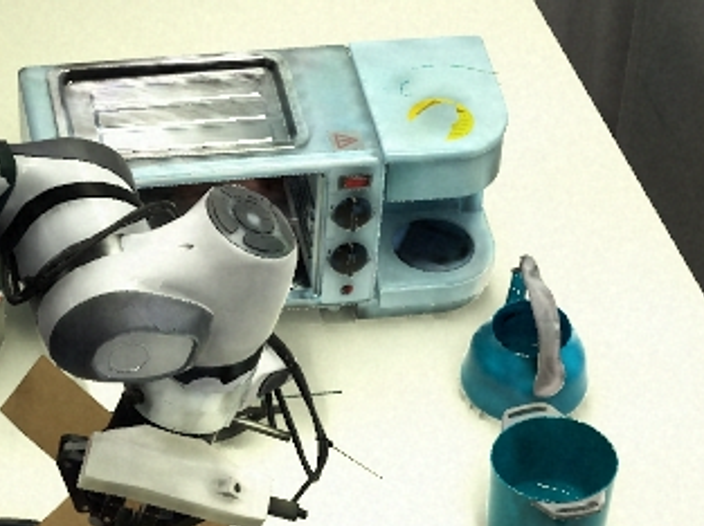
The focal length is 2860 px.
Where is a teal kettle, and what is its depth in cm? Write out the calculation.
Location: (531, 369)
Opposite edges: (484, 321), (588, 382)
Size in pixels = sqrt((588 - 484)^2 + (382 - 321)^2) = 121 px
Real size ≈ 11.6 cm
Depth = focal length * real size / size in pixels = 2860 * 11.6 / 121 = 274.2 cm
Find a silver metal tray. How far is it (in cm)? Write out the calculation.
Location: (147, 124)
Opposite edges: (54, 114), (298, 98)
Size in pixels = sqrt((298 - 54)^2 + (114 - 98)^2) = 245 px
Real size ≈ 22.9 cm
Depth = focal length * real size / size in pixels = 2860 * 22.9 / 245 = 267.3 cm
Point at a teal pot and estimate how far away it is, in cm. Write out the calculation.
Location: (570, 475)
Opposite edges: (488, 472), (611, 497)
Size in pixels = sqrt((611 - 488)^2 + (497 - 472)^2) = 126 px
Real size ≈ 11.1 cm
Depth = focal length * real size / size in pixels = 2860 * 11.1 / 126 = 252.0 cm
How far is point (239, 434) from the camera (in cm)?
265.1
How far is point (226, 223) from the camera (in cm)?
190.4
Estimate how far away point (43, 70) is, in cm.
269.3
